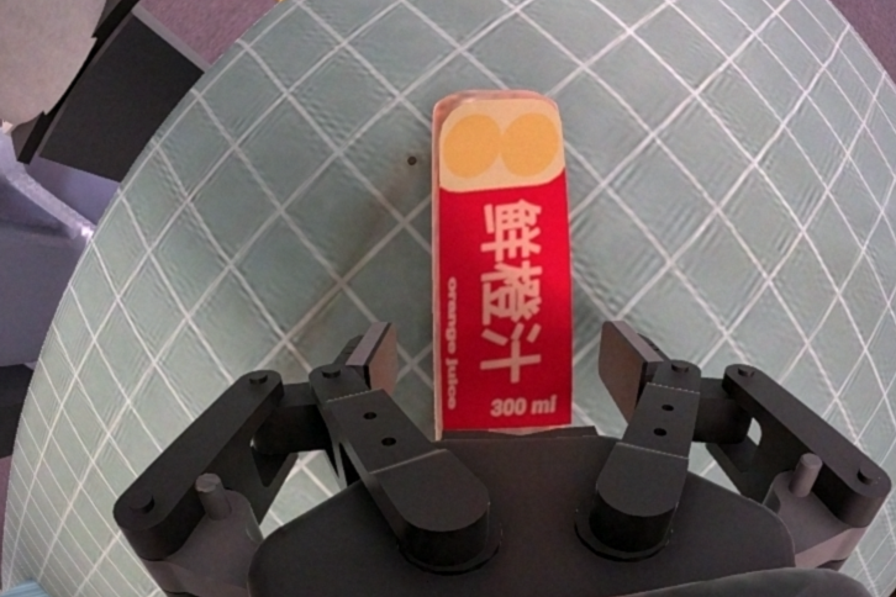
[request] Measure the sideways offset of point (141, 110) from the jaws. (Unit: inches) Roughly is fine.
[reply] 12 inches left
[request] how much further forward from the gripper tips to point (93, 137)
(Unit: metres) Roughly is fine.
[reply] 0.12 metres
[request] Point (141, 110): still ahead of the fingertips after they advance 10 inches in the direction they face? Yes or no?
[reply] no
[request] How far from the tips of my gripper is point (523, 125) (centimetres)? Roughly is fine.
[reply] 8 centimetres
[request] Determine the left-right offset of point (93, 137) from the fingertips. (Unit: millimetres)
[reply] 340 millimetres left
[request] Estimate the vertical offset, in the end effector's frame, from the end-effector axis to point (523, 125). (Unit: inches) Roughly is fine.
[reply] 3 inches up
